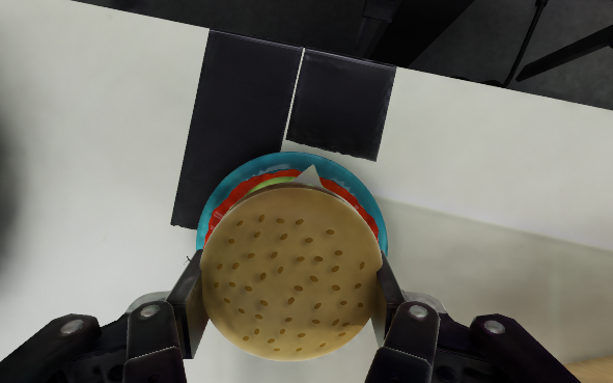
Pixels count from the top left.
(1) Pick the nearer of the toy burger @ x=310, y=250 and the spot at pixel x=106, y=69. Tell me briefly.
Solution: The toy burger @ x=310, y=250, it seems.
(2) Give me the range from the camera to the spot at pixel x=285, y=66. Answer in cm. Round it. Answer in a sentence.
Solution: I'd estimate 18 cm.
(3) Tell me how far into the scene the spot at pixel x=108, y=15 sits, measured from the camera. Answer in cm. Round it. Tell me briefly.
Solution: Around 18 cm.
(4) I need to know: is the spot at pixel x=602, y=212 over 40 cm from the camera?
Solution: No.
